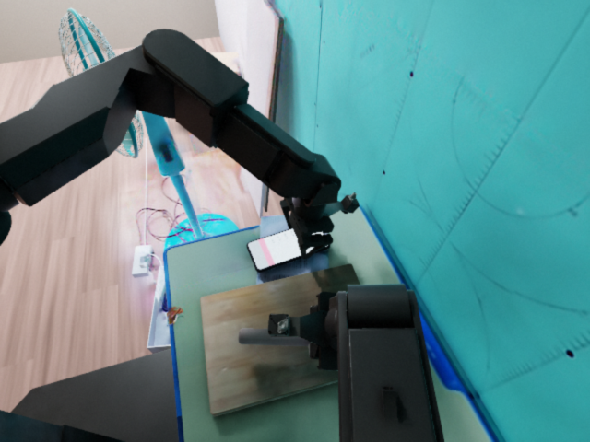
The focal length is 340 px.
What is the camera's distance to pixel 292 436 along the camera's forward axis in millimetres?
506

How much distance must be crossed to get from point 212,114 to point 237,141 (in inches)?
2.16

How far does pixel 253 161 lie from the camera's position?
0.532 m

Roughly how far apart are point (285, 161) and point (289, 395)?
1.220ft

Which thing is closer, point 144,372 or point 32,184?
point 32,184

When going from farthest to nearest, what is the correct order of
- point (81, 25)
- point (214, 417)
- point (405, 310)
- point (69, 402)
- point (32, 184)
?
point (69, 402)
point (81, 25)
point (214, 417)
point (32, 184)
point (405, 310)

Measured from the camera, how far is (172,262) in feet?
2.266

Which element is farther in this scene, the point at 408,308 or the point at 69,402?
the point at 69,402

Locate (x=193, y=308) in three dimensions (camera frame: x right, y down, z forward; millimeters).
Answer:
(-191, 163, 631)

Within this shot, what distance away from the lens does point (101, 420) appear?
0.961 m

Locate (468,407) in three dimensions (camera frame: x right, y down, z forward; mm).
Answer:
(275, 295, 533)

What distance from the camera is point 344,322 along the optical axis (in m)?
0.320

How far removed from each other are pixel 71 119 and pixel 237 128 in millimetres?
217

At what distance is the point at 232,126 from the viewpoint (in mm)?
521

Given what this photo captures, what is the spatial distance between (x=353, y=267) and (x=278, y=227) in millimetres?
184

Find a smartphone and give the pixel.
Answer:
[274, 254]

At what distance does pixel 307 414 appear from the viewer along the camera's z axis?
524mm

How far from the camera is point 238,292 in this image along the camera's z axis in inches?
24.85
